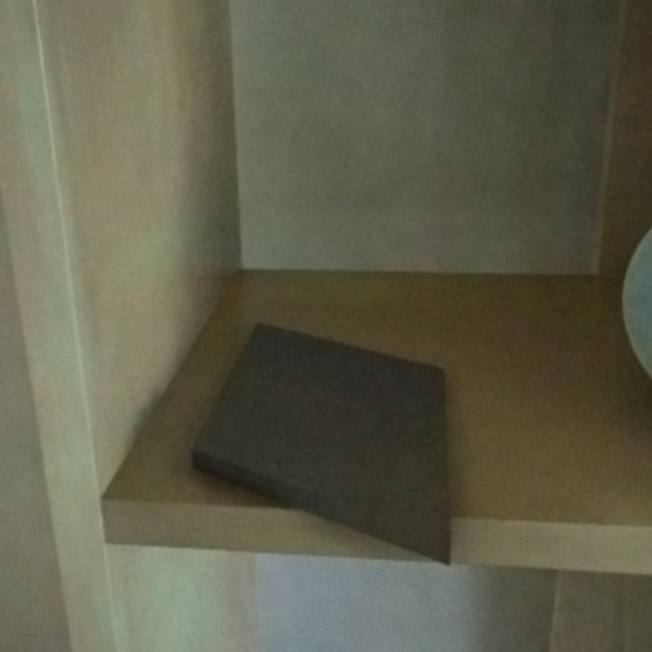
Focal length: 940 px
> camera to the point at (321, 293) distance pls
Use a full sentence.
Along the camera's viewing axis, the point at (321, 293) is 47.2 cm out.
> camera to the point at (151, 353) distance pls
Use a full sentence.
Along the camera's viewing axis, the point at (151, 353) is 34.8 cm out.
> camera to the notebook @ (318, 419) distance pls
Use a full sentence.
Along the camera's viewing axis, the notebook @ (318, 419) is 33.0 cm out.
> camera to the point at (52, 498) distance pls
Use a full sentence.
Along the camera's viewing axis, the point at (52, 498) is 29.4 cm out.
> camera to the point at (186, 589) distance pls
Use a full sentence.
Along the camera's viewing axis, the point at (186, 589) is 40.8 cm out.
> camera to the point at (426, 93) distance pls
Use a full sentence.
Along the camera's viewing axis, the point at (426, 93) is 50.3 cm out.
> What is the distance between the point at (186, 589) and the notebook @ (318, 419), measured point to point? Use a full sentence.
The notebook @ (318, 419) lies at a distance from the point at (186, 589) of about 12.9 cm.
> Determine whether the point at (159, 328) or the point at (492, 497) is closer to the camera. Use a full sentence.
The point at (159, 328) and the point at (492, 497) differ in depth, and the closer of them is the point at (492, 497).
